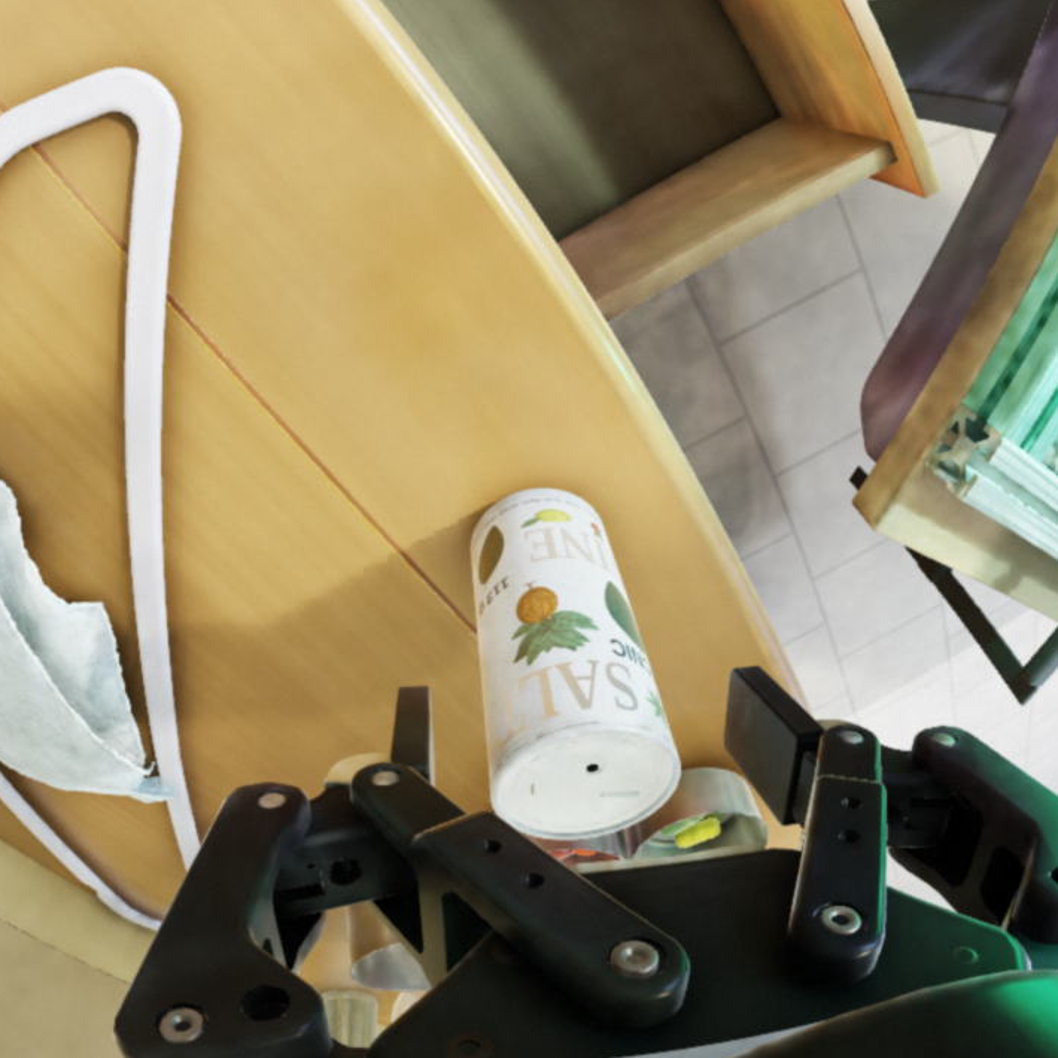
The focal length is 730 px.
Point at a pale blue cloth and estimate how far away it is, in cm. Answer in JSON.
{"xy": [24, 687], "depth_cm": 21.5}
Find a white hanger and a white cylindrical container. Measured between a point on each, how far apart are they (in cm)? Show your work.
White hanger: pixel (58, 113), depth ≈ 13.4 cm
White cylindrical container: pixel (589, 713), depth ≈ 14.2 cm
Gap in the image plane ≈ 18.5 cm
Depth gap = 14.2 - 13.4 = 0.8 cm
Distance = √(gap in the image plane² + depth gap²) = √(18.5² + 0.8²) = 18.5 cm
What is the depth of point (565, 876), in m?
0.083
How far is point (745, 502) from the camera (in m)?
1.271
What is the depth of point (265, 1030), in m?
0.063
